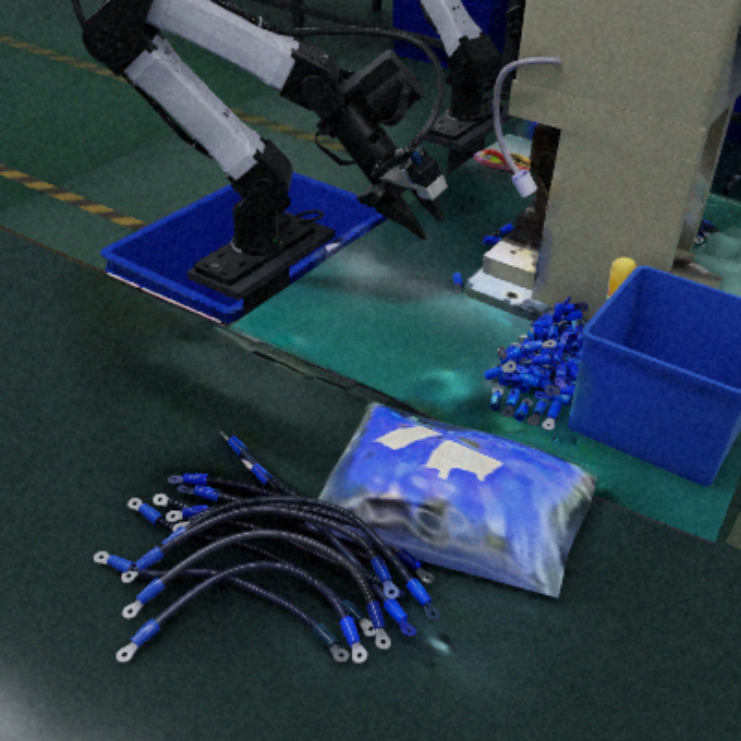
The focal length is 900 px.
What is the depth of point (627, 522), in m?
0.931
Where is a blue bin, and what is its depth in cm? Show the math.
Position in the image: (716, 354)
Edges: (631, 455), (704, 284)
Size in the image = √((704 - 631)² + (455 - 284)²) = 186 px
True size ≈ 22.1 cm
Depth = focal length × true size / size in the image = 900 × 22.1 / 186 = 106.9 cm
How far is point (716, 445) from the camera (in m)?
0.939
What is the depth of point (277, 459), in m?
0.981
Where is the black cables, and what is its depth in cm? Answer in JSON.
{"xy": [373, 607], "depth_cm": 81.0}
